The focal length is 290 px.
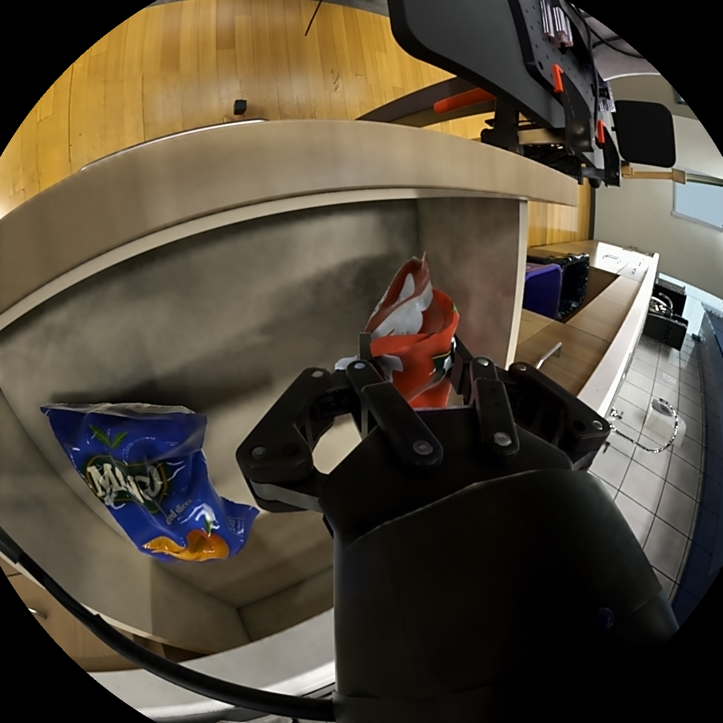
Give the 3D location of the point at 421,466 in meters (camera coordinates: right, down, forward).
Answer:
(0.016, 0.028, 0.072)

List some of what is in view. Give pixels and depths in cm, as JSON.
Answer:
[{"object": "blue chip bag", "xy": [184, 522], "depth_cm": 12.7}]

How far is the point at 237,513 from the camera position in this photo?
0.160 meters

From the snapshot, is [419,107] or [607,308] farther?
[607,308]

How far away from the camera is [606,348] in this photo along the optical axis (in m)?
0.433

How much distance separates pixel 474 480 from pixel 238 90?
1.006m

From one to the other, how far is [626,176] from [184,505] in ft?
2.628

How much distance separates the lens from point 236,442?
0.205 meters

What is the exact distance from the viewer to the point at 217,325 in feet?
0.543

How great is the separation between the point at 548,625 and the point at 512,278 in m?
0.186

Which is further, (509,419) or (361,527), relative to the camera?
(509,419)

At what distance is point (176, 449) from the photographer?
13.0 cm

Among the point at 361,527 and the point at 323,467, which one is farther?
the point at 323,467

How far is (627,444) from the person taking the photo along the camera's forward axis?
82.2 cm

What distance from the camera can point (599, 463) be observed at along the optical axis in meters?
0.799

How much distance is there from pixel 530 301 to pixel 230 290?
1.180 metres

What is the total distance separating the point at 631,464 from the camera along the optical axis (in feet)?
2.421

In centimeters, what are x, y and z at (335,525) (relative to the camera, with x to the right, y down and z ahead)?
(-0.7, 4.2, 6.5)
